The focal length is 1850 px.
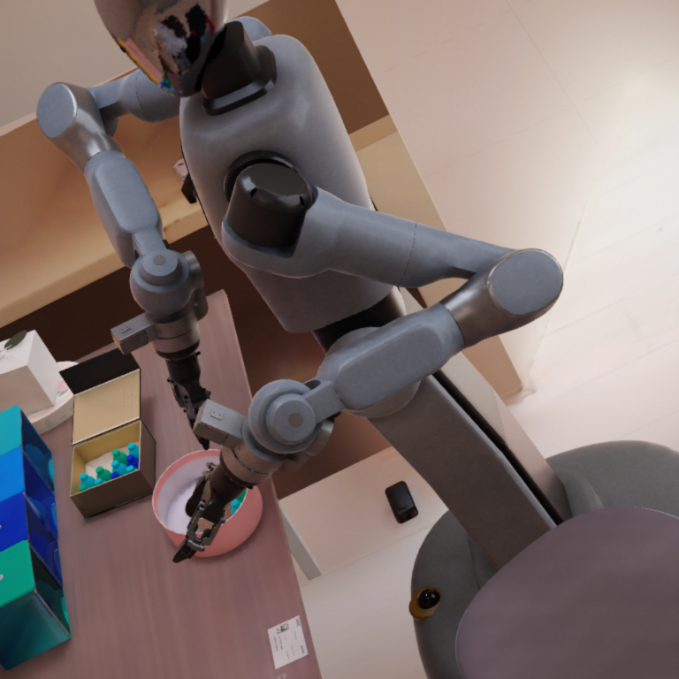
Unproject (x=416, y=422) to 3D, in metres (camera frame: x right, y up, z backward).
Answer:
(0.115, -0.123, -2.762)

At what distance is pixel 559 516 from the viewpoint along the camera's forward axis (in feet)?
9.647

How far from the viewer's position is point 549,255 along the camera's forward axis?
238.4cm

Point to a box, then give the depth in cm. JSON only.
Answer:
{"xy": [106, 401], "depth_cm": 315.7}

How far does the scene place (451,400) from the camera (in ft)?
9.024

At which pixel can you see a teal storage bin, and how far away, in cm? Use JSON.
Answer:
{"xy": [20, 427], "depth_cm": 310.1}

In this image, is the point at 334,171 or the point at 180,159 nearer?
the point at 334,171

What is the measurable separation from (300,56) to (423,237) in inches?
13.02

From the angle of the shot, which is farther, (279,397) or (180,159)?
(180,159)

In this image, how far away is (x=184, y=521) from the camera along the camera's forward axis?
2.920 meters

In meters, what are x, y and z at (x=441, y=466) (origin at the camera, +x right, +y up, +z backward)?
(0.155, -0.193, -2.817)

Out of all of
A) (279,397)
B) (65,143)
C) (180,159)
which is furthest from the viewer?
(180,159)

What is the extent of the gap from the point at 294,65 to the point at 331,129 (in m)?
0.099

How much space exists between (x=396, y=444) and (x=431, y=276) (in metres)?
0.454

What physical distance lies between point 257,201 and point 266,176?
4.7 centimetres

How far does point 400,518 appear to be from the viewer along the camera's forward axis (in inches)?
145.15

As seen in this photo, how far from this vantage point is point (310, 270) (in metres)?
2.390

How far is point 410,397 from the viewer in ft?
8.846

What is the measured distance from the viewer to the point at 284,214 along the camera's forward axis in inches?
92.27

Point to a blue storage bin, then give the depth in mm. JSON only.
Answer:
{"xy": [20, 518], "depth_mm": 2902}
